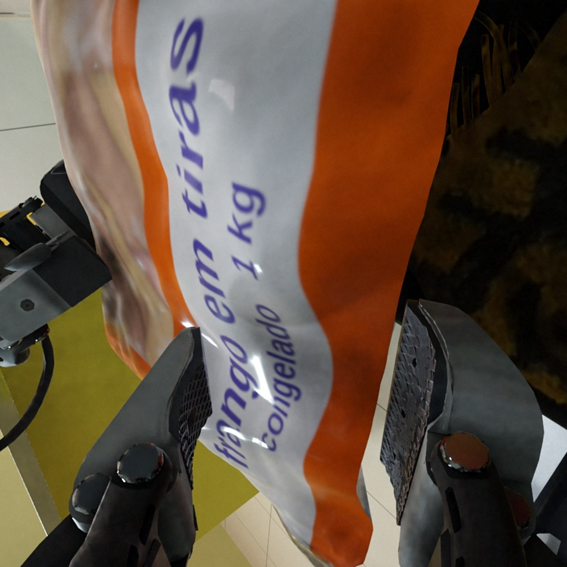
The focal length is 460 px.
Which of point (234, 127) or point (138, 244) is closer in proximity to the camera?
point (234, 127)

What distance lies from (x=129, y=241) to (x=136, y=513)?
0.10 metres

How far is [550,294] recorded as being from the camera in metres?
0.15

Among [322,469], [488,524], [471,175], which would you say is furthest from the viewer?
[471,175]

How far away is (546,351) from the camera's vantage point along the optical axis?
5.87 inches

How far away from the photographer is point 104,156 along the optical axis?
0.446 ft

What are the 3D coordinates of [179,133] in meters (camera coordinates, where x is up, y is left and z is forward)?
(0.035, 0.024, 0.105)

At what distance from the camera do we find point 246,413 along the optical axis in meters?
0.15

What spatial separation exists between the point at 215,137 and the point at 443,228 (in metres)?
0.11

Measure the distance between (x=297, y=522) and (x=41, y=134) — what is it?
165.4cm

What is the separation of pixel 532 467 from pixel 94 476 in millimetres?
82

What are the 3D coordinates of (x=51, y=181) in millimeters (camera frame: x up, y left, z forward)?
(49, 110, 217)

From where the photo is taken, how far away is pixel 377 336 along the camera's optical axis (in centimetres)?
11.0

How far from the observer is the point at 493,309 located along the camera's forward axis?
0.531 ft

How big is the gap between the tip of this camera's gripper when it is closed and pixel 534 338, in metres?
0.08

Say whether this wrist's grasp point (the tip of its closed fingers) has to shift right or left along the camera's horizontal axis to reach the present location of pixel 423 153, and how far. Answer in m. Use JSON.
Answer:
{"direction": "right", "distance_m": 0.020}

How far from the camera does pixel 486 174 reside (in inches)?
6.08

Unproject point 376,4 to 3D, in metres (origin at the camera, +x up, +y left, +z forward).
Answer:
(0.043, -0.014, 0.071)

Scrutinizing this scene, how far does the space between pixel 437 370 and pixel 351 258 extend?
27 millimetres

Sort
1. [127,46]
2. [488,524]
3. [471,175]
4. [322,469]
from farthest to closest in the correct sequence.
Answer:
[471,175]
[322,469]
[127,46]
[488,524]

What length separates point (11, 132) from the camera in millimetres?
1440

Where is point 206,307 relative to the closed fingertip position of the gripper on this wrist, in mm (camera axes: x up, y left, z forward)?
(7, 28, 5)

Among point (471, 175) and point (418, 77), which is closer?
point (418, 77)

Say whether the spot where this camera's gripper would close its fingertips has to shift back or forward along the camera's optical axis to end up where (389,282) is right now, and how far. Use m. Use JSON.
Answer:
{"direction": "back", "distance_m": 0.038}

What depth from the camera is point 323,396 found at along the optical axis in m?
0.13

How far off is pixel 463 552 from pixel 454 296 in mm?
119
